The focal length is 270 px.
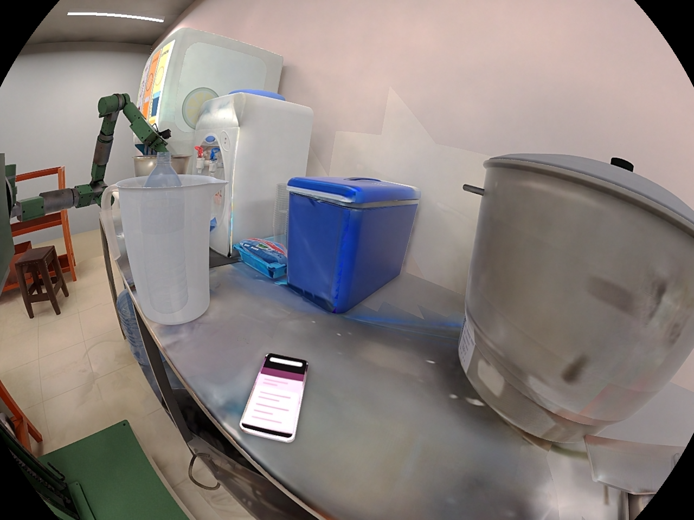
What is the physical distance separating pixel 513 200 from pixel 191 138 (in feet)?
3.275

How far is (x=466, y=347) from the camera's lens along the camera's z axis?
16.46 inches

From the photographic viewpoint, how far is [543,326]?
241mm

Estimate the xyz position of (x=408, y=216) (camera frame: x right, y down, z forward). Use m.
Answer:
(0.177, -0.124, 0.749)

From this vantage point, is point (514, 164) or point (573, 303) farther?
point (514, 164)

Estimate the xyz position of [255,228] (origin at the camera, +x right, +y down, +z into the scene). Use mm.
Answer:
(-289, -100, 809)

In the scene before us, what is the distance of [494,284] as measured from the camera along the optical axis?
1.058 ft

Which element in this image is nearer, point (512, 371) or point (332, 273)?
point (512, 371)

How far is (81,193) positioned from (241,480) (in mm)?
1105

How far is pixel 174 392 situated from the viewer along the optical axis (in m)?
0.860

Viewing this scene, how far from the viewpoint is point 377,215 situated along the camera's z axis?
22.60 inches

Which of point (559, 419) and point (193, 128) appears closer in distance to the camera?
point (559, 419)

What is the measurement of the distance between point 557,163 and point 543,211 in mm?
56

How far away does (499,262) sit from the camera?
12.39 inches

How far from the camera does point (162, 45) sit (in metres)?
0.611

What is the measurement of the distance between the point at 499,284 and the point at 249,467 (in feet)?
3.136

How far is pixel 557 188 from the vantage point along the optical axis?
216 mm
